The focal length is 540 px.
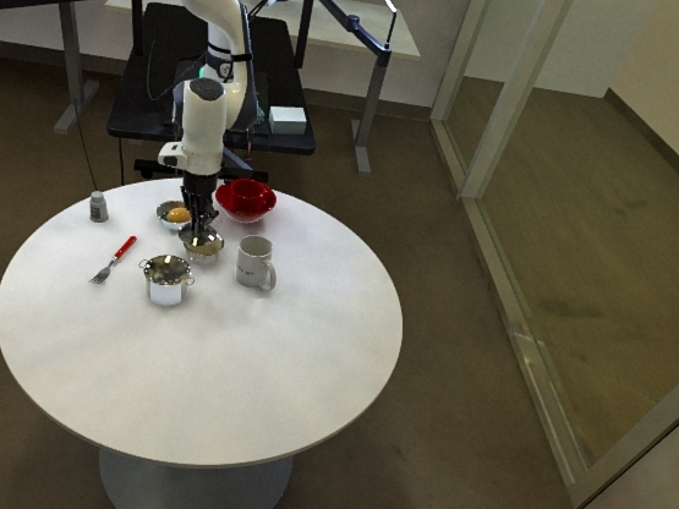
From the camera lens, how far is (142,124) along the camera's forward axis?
1508mm

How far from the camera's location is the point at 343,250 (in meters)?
1.45

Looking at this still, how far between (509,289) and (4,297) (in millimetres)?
2113

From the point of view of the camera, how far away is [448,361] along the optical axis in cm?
220.9

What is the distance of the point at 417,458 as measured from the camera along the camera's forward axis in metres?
1.83

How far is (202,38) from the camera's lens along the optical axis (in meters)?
2.10

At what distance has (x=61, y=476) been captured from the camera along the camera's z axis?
1509mm

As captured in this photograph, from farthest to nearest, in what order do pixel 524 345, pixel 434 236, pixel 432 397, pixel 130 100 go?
pixel 434 236 → pixel 524 345 → pixel 432 397 → pixel 130 100

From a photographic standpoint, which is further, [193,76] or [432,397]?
[432,397]

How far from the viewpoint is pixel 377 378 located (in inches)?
44.64

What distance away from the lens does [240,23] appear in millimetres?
1114

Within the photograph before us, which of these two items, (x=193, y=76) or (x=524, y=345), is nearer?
(x=193, y=76)

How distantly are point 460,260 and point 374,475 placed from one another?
1310 millimetres

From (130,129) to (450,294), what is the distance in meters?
1.61

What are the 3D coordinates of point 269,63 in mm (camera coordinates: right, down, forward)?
(-262, -711, 2036)

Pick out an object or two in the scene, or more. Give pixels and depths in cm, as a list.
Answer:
- silver pot (163, 294): 113.3 cm
- white mug (255, 247): 127.7 cm
- white box (291, 125): 162.1 cm

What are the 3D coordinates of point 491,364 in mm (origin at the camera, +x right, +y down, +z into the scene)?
(612, 447, 2251)

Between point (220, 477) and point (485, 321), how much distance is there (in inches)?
53.55
